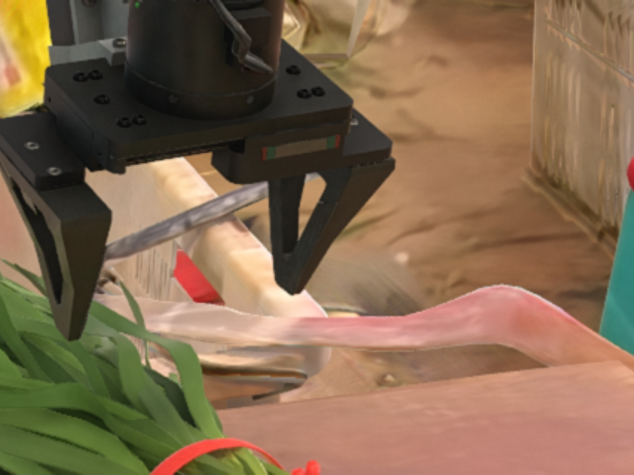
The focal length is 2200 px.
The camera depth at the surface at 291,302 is 124.4 cm.
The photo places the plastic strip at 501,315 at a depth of 115.5 cm.
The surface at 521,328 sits 114.5 cm from the camera.
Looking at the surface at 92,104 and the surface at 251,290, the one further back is the surface at 251,290.
